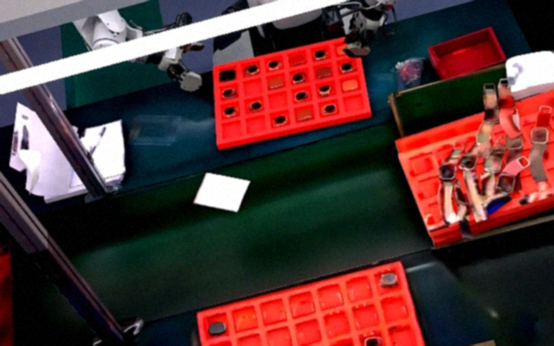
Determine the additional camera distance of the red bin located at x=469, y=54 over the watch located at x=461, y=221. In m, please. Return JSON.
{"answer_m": 0.42}
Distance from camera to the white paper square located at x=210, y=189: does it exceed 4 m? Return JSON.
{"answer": false}
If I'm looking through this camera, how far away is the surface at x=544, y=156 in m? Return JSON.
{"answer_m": 2.02}
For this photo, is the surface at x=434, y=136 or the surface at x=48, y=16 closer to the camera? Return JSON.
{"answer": "surface at x=48, y=16"}
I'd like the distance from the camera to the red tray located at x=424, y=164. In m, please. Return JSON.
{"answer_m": 2.07}
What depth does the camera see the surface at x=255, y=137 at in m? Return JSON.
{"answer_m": 2.29}
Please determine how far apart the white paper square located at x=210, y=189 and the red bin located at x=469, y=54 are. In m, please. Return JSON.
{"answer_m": 0.76}
